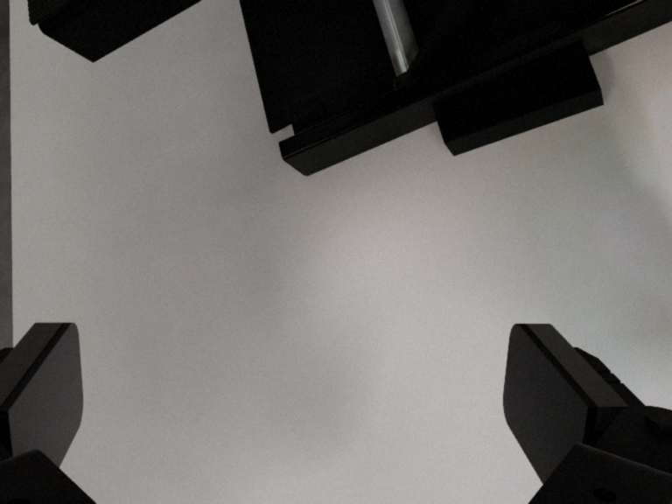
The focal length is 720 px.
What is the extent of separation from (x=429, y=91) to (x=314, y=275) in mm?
171

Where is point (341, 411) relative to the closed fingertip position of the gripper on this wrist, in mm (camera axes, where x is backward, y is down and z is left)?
(-403, 101, -12)

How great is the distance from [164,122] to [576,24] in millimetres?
383

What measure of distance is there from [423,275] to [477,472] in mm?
148

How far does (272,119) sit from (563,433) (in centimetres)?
54.4

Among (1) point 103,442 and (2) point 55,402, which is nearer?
(2) point 55,402

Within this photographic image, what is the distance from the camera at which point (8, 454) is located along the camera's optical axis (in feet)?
0.298

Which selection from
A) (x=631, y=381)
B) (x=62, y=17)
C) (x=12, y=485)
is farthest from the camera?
(x=631, y=381)

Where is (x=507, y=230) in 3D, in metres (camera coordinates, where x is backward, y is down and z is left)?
(-0.534, -0.016, -0.126)

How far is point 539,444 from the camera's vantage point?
0.130m

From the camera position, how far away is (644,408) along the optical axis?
0.108 metres

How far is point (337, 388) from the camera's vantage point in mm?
559

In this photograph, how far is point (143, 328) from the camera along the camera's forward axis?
648mm

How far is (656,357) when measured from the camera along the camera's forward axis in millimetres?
474

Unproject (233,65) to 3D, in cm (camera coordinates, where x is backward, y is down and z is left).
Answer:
(-67.5, -17.4, 9.6)

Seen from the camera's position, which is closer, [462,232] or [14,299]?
[462,232]

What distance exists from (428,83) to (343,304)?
0.182 metres

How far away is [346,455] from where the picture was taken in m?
0.544

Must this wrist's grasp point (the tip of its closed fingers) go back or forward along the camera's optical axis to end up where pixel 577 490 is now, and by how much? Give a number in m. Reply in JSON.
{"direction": "back", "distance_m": 0.072}

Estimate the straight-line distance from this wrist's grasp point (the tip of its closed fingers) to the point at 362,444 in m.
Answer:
0.410

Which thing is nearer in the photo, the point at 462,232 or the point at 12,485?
the point at 12,485

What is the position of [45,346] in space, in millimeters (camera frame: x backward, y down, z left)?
(-124, 16, 50)

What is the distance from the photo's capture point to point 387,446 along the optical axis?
0.533 metres

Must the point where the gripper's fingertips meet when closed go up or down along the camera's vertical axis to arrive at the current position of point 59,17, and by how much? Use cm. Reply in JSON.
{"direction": "up", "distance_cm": 14.6}

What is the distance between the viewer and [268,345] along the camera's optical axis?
59.3 cm

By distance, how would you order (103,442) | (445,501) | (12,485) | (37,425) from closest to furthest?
(12,485) → (37,425) → (445,501) → (103,442)

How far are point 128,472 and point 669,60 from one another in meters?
0.537
